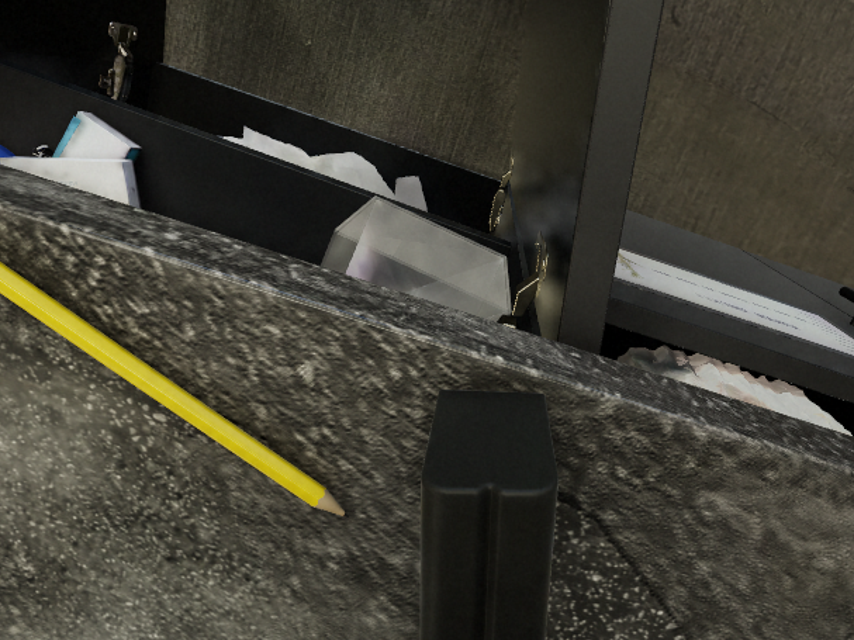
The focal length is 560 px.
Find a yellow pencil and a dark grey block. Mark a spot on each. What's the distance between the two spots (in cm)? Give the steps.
Yellow pencil: pixel (237, 439), depth ≈ 20.2 cm
Dark grey block: pixel (467, 576), depth ≈ 15.6 cm
Difference across the image ≈ 9.0 cm
Depth difference = 20.2 - 15.6 = 4.6 cm
Total distance = sqrt(difference across the image^2 + depth difference^2) = sqrt(9.0^2 + 4.6^2) = 10.1 cm
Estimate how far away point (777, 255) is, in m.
1.075
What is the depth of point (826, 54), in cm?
96.3
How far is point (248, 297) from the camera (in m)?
0.192
